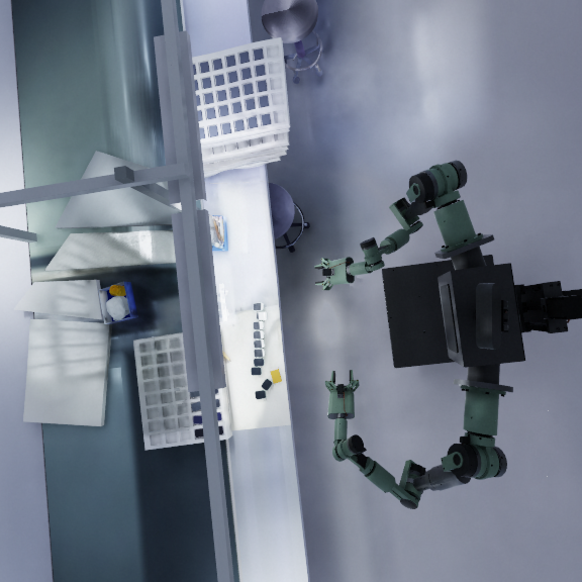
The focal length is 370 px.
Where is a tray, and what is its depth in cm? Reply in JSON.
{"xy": [171, 426], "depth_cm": 158.8}
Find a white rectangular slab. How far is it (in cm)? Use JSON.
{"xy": [71, 364], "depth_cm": 168.1}
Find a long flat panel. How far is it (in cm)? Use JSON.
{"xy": [142, 243], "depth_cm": 168.9}
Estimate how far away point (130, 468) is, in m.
1.657
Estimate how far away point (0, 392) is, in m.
1.751
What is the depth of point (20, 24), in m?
1.819
